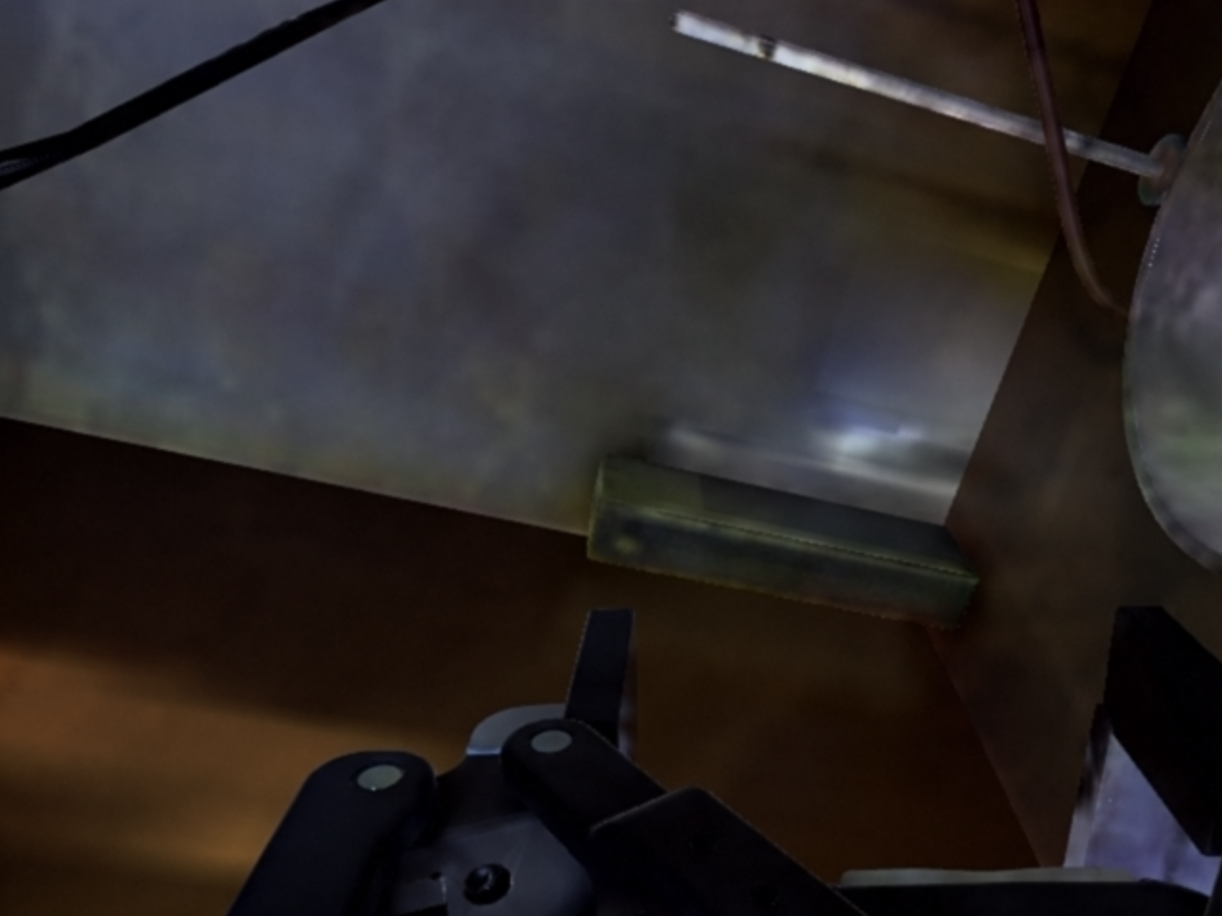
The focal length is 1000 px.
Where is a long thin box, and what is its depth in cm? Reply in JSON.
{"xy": [920, 588], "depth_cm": 32.6}
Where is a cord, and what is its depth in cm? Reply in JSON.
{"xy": [1066, 182], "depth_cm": 22.1}
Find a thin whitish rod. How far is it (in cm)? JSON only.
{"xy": [737, 37], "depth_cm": 24.1}
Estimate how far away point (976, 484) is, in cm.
34.7
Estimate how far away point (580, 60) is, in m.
0.289
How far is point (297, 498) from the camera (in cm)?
32.6
